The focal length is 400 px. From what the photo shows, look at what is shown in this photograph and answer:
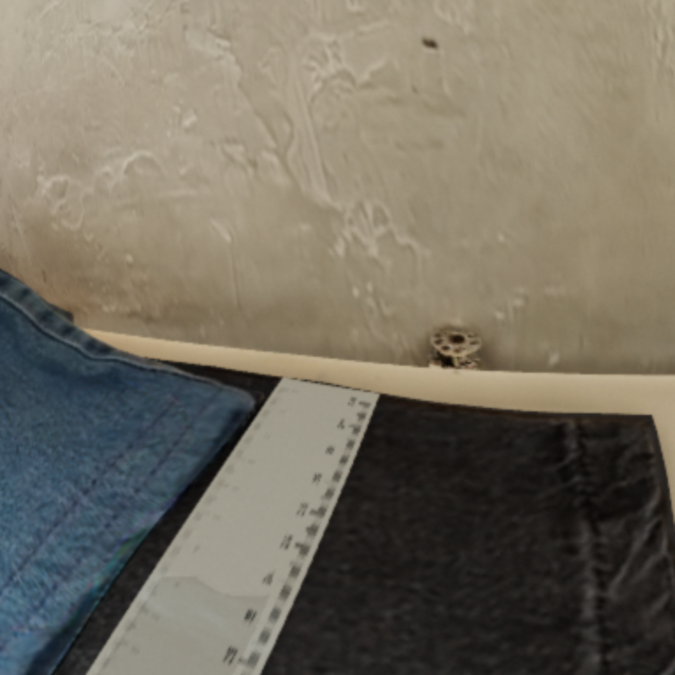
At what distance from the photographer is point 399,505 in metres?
0.09

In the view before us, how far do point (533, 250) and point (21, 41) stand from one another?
264 mm

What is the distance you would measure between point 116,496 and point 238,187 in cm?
11.7

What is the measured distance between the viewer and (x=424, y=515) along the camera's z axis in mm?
90

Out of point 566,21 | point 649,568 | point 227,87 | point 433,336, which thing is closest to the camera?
point 649,568

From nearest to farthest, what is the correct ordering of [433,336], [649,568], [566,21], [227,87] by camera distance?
[649,568], [566,21], [227,87], [433,336]

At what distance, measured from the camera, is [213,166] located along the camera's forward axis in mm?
143

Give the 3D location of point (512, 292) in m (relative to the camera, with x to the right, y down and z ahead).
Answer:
(0.066, -0.016, 0.142)

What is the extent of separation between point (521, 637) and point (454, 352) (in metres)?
0.10

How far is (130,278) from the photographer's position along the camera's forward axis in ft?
0.61

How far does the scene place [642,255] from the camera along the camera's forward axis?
0.388 feet

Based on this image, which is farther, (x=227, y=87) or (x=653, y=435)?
(x=227, y=87)

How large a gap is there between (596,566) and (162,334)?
8.23 inches

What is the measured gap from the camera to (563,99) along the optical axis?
0.324 feet

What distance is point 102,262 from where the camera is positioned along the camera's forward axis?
0.19 metres

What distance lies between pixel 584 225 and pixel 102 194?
8.16 inches

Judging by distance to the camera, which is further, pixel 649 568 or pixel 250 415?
pixel 250 415

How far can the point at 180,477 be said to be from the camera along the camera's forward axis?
0.10 m

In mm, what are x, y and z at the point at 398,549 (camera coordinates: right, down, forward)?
(13, 49, 84)

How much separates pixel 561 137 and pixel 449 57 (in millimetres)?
45

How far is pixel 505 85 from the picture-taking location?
0.335ft

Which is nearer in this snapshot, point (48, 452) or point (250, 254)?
point (48, 452)

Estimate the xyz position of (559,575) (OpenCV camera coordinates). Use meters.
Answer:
(0.048, 0.054, 0.070)
